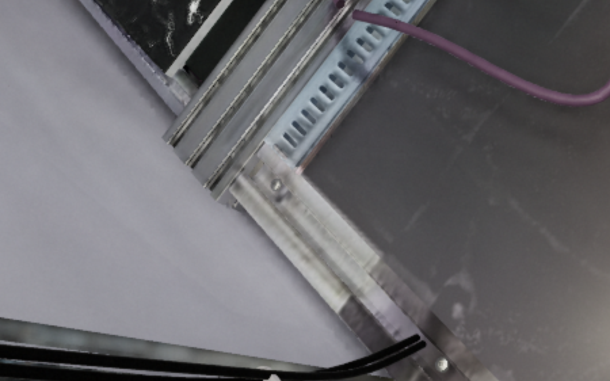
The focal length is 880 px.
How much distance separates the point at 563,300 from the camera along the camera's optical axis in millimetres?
494

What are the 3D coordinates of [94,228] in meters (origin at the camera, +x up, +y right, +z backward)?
(-0.020, -0.112, -0.495)

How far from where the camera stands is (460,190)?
0.553 m

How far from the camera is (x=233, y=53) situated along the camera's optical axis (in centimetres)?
70.7

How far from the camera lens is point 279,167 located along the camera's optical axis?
2.126 ft

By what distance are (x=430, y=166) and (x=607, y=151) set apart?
0.393 feet

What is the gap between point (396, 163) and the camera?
1.929 feet

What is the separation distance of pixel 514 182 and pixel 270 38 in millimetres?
248

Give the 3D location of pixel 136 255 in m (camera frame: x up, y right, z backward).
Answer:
(-0.036, -0.091, -0.500)

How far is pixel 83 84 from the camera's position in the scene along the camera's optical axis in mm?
713

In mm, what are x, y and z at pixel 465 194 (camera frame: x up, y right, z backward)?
(-3, 102, -550)

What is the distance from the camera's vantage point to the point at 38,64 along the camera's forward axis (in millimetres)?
681

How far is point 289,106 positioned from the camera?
0.658 m

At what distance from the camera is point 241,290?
0.558m

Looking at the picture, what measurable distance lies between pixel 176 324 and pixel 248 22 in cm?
33.5
